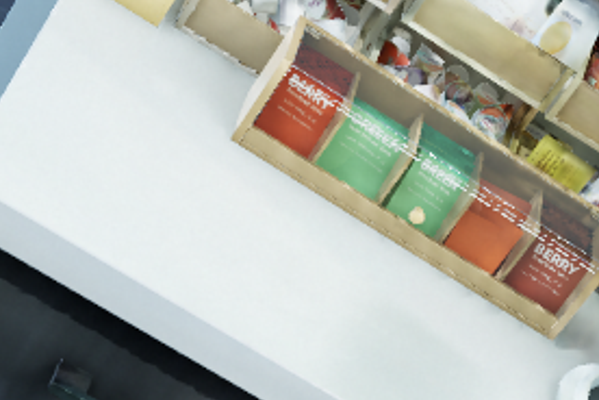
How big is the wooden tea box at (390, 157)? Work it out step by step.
True size ≈ 36.7 cm
Edges: (260, 73), (594, 290)
Apparent size = sqrt((594 - 260)^2 + (290 - 73)^2) = 398 px
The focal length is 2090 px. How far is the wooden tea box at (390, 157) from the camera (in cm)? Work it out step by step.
Depth = focal length * true size / apparent size = 2090 * 36.7 / 398 = 192.7 cm
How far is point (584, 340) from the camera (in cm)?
203.5
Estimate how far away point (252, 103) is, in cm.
188.6
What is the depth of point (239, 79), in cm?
200.1
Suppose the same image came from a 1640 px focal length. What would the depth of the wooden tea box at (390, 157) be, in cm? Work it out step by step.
Depth = focal length * true size / apparent size = 1640 * 36.7 / 398 = 151.2 cm
